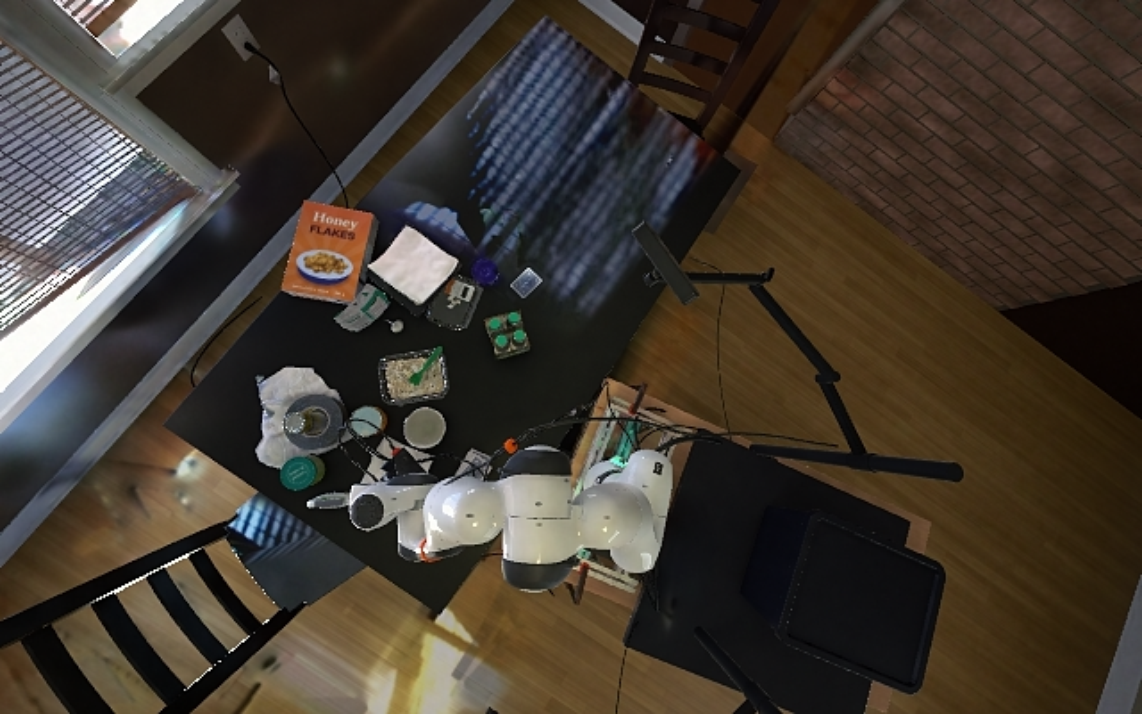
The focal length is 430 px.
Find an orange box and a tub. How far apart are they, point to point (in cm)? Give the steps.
Orange box: at (316, 263), depth ≈ 126.1 cm
Tub: at (796, 579), depth ≈ 107.9 cm
Difference across the image ≈ 156.2 cm
Depth difference = 126.1 − 107.9 = 18.2 cm
Total distance = √(difference across the image² + depth difference²) = √(156.2² + 18.2²) = 157.3 cm
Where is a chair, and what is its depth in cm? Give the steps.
Position in the image: (736, 61)
Edges: (647, 19), (740, 69)
Apparent size = √((740 − 647)² + (69 − 19)²) = 106 px
Physical size ≈ 40.5 cm
Depth = focal length × physical size ÷ apparent size = 430 × 40.5 ÷ 106 = 164.3 cm
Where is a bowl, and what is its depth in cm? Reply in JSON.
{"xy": [418, 434], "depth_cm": 127.0}
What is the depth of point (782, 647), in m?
1.28
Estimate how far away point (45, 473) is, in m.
1.64
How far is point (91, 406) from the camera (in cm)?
163.4
